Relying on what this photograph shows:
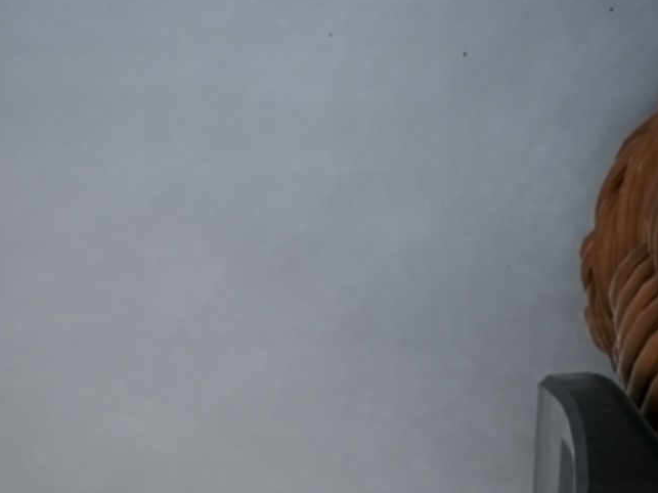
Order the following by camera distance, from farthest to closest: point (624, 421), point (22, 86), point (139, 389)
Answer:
point (139, 389), point (22, 86), point (624, 421)

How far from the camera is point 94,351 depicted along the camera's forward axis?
0.504 ft

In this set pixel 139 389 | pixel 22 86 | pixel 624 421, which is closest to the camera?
pixel 624 421

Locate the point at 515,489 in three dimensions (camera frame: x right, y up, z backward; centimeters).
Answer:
(3.9, -5.1, -19.4)

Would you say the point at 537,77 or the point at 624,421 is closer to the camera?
the point at 624,421

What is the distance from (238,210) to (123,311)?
0.025m

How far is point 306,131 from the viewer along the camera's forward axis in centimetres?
15.2

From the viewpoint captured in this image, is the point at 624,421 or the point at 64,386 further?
the point at 64,386

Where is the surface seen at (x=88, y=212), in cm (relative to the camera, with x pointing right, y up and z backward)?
(-3.8, 0.5, -14.5)

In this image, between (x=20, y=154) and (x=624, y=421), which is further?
(x=20, y=154)

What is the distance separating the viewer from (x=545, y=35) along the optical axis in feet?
0.524

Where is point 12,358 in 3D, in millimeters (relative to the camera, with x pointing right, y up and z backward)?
(-51, -18, -150)

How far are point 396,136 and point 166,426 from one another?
6.5 cm

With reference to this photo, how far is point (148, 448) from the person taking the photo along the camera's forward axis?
16.3 cm

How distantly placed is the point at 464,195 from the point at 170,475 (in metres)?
0.073

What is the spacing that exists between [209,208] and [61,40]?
0.035 meters

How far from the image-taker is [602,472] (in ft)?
0.259

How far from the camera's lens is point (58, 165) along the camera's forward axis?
0.141 m

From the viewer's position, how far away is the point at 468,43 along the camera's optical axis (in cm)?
15.6

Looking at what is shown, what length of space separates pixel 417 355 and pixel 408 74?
53 mm

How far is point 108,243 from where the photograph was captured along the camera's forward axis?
0.148 metres

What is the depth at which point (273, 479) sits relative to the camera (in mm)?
174

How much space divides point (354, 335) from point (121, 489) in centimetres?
5.0
